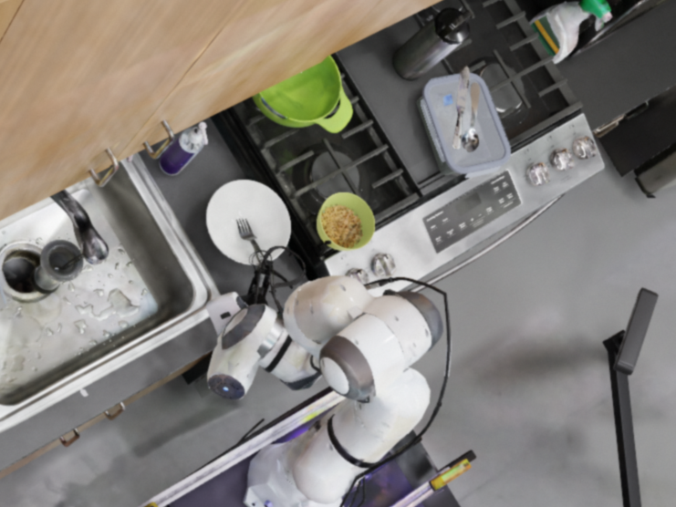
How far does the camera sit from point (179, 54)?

2.41 m

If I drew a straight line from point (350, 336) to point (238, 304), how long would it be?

0.50 m

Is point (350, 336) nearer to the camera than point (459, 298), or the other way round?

point (350, 336)

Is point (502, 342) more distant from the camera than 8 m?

no

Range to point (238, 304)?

3.23 m

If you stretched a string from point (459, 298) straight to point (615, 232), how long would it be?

0.56 m

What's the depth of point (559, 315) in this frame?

4.79 m

